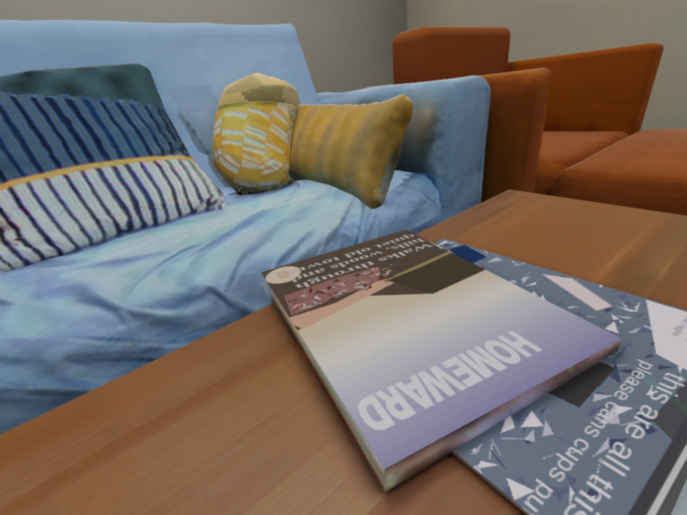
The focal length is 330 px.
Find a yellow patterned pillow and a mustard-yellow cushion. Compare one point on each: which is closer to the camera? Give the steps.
Yellow patterned pillow: at (253, 132), depth ~ 90.9 cm
Mustard-yellow cushion: at (364, 143), depth ~ 67.1 cm
Comparison: 67.1 < 90.9
Closer to the camera: mustard-yellow cushion
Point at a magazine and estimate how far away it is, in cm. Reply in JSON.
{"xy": [440, 322], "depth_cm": 27.7}
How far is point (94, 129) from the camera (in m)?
0.706
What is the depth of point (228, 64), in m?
1.027
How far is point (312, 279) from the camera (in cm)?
36.2
